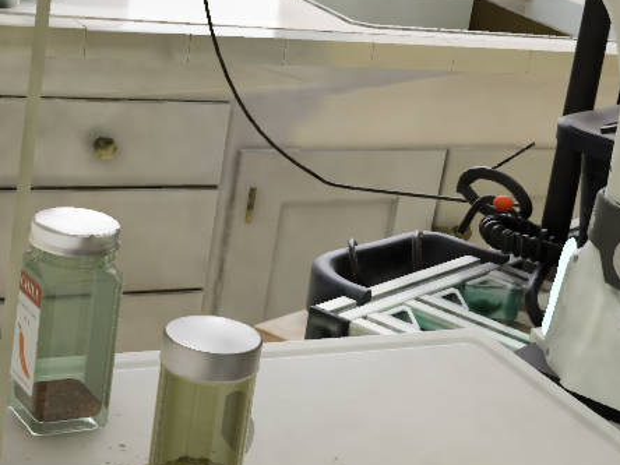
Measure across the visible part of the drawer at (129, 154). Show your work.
Physical span ≈ 12.2 cm
Edge pixels: (129, 185), (131, 100)
Apparent span = √((131 − 129)² + (185 − 100)²) = 85 px
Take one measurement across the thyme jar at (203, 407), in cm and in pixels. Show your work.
Physical span ≈ 4.3 cm
Edge pixels: (155, 402), (251, 413)
Apparent span = √((251 − 155)² + (413 − 402)²) = 97 px
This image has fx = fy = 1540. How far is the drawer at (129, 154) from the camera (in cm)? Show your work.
Depth = focal length × physical span / apparent span = 1540 × 12.2 / 85 = 221.0 cm
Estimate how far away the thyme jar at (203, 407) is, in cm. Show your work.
Depth = focal length × physical span / apparent span = 1540 × 4.3 / 97 = 68.3 cm
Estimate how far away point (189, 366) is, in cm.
66.6
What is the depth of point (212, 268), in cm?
229.5
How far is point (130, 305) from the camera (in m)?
2.225
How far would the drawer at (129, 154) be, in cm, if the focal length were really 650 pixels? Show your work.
Depth = focal length × physical span / apparent span = 650 × 12.2 / 85 = 93.3 cm
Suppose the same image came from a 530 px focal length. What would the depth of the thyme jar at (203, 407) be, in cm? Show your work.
Depth = focal length × physical span / apparent span = 530 × 4.3 / 97 = 23.5 cm
